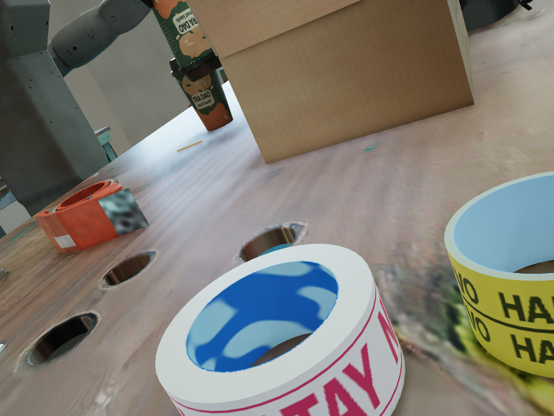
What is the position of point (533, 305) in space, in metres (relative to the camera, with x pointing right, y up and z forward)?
(0.094, -0.036, 0.182)

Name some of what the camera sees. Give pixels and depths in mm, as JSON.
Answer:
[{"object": "tape dispenser", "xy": [79, 212], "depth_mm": 580}]

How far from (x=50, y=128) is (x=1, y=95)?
0.354 feet

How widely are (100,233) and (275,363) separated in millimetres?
450

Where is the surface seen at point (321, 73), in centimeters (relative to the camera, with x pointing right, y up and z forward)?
(4.7, 14.4, 53.4)

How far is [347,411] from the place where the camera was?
0.195 metres

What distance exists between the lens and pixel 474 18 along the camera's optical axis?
79.3 centimetres

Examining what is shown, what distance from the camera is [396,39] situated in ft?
1.621

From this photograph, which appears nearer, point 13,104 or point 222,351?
point 222,351

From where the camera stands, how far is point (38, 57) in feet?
3.525

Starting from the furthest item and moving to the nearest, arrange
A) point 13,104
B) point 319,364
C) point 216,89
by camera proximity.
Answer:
point 13,104 → point 216,89 → point 319,364

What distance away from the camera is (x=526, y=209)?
0.806 ft

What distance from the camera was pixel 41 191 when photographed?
3.498ft

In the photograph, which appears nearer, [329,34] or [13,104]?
[329,34]

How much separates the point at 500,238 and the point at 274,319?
0.127 m

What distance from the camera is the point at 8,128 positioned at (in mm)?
1012

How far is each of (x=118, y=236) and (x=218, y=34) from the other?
25.9 centimetres

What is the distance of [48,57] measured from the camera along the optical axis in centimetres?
111.5
